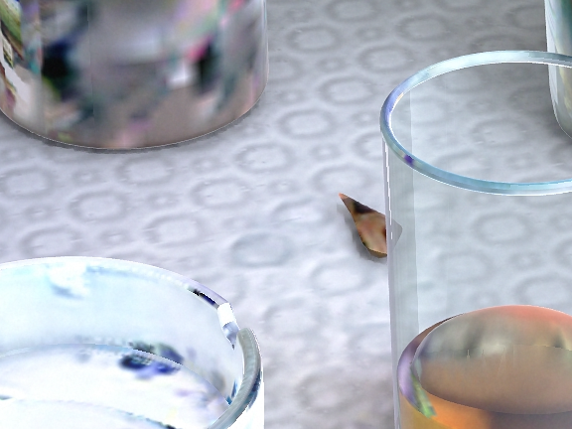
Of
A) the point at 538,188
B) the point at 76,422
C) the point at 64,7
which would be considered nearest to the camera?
the point at 538,188

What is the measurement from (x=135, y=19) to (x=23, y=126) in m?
0.050

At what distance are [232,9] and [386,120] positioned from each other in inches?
6.64

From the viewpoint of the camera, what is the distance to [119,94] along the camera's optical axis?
79.2cm

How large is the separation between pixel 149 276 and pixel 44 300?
2.6 centimetres

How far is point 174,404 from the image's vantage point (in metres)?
0.689

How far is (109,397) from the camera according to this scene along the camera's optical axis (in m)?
0.692

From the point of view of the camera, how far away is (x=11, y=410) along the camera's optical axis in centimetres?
68.9

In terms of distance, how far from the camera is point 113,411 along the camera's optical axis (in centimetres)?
68.7

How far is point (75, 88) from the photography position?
2.602 ft

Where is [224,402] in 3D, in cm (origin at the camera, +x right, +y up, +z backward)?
(-1.4, -4.2, -68.8)

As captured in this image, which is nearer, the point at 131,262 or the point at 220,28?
the point at 131,262

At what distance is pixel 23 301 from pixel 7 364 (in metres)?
0.015

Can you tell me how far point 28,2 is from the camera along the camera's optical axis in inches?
30.98

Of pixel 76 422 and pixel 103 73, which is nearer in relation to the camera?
pixel 76 422

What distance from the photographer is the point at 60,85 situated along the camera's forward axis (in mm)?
795

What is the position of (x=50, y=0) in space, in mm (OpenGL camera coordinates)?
(-60, 54, -782)

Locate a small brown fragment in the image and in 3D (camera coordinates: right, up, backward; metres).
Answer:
(374, 236), at (0.022, -0.005, -0.755)
